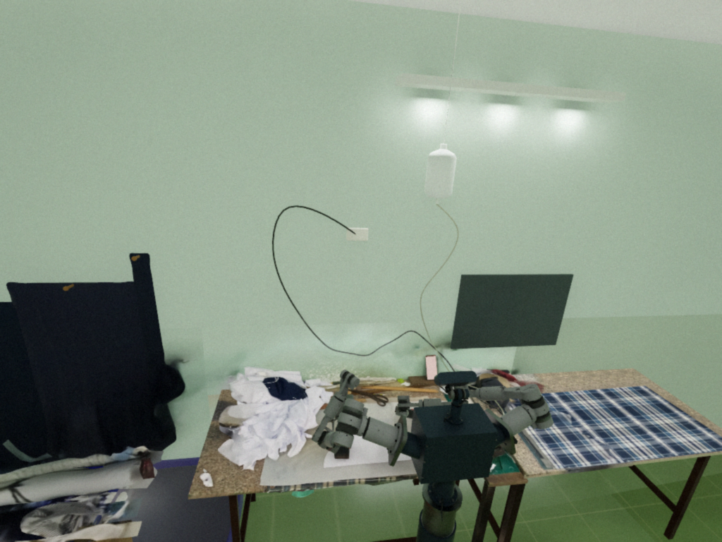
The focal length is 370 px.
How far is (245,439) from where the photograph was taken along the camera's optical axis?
184.0 centimetres

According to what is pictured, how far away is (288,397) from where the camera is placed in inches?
83.98

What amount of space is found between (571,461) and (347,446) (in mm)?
1279

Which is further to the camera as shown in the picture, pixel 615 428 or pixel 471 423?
pixel 615 428

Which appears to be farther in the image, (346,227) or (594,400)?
(594,400)

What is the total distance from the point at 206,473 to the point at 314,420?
55.9cm

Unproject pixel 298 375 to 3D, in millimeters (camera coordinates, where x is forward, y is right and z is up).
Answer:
(2318, -387, -645)

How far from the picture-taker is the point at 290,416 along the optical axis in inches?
76.61

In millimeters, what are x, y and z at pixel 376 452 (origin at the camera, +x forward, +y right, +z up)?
(1880, 80, -909)

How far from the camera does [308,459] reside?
1.815m

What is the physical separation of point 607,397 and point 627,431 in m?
0.310

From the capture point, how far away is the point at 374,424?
1.392m

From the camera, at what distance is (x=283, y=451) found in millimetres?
1840

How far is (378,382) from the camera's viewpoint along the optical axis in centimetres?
243.0

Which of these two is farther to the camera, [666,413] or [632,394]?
[632,394]

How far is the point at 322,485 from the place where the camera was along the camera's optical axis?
5.561 ft

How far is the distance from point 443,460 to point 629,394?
5.950ft
